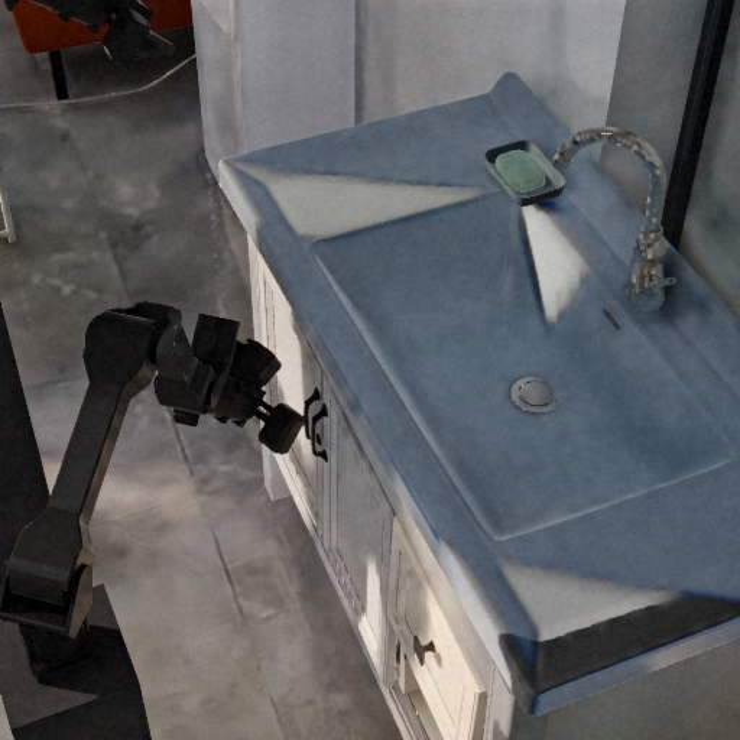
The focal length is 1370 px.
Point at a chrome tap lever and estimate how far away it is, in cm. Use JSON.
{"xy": [648, 288], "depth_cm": 180.0}
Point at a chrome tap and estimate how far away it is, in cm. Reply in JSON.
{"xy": [655, 255], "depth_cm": 182.6}
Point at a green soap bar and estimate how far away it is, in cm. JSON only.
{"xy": [525, 177], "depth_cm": 204.1}
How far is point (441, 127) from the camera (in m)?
2.166
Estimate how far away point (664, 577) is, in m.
1.568
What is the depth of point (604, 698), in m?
1.610
